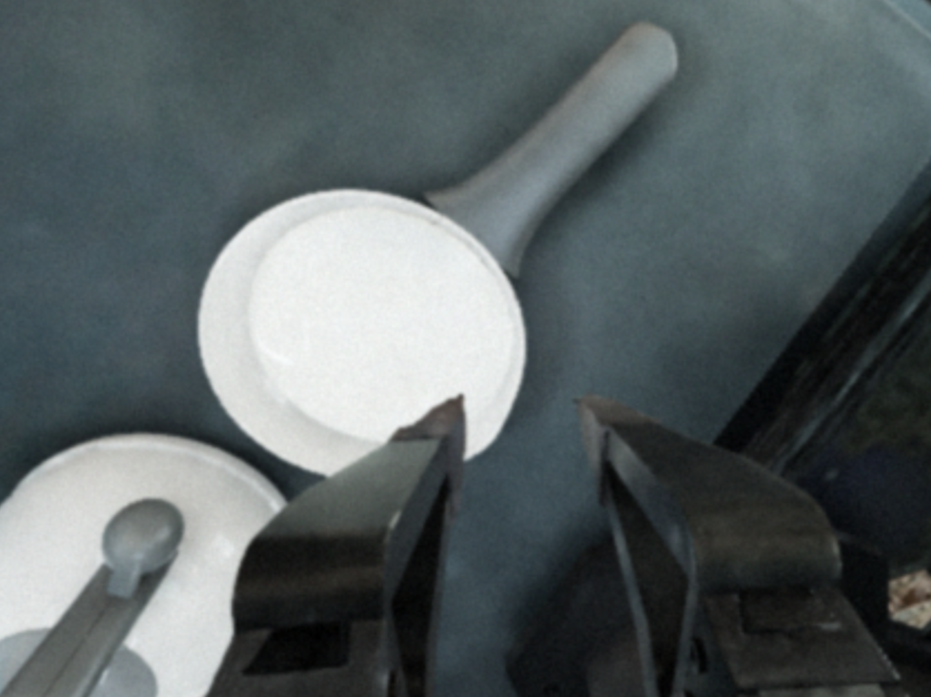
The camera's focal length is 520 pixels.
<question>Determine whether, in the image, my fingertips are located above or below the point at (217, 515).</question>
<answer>Above.</answer>
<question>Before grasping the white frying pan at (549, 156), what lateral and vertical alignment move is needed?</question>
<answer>Right by 1.2 cm, up by 6.2 cm.</answer>
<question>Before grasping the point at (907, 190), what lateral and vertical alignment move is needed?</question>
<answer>Right by 17.0 cm, up by 4.1 cm.</answer>
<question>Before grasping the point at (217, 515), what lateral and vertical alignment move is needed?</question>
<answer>Left by 11.9 cm, down by 7.5 cm.</answer>
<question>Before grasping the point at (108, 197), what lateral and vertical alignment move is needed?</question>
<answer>Left by 14.7 cm, up by 4.6 cm.</answer>
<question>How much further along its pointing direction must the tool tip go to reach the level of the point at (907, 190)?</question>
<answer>Approximately 9.1 cm.</answer>
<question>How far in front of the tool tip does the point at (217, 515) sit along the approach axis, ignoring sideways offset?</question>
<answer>Approximately 4.0 cm.</answer>
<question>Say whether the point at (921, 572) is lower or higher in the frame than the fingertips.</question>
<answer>Lower.</answer>
